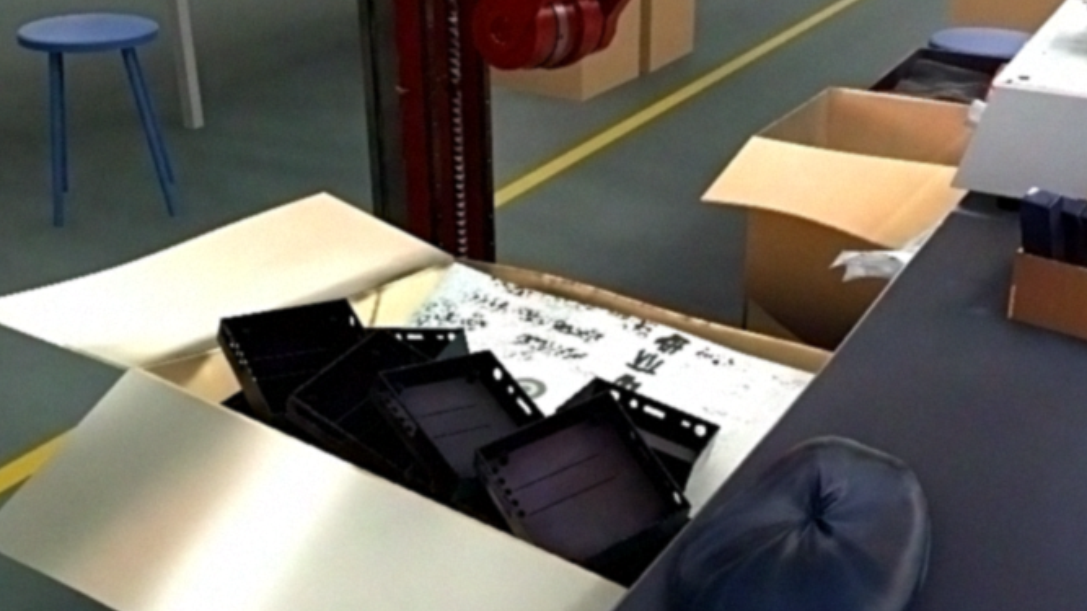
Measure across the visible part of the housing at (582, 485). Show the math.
Real size ≈ 11.1 cm
Edge pixels: (507, 522), (653, 452)
Size in the image = √((653 - 507)² + (522 - 452)²) = 162 px
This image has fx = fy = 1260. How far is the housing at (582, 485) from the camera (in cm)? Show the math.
Distance = focal length · real size / size in the image = 1260 · 11.1 / 162 = 86.3 cm
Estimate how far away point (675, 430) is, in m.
0.995
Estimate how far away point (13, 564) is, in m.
1.866
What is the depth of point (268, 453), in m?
0.900
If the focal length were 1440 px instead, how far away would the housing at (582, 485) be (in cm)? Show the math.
Distance = focal length · real size / size in the image = 1440 · 11.1 / 162 = 98.7 cm
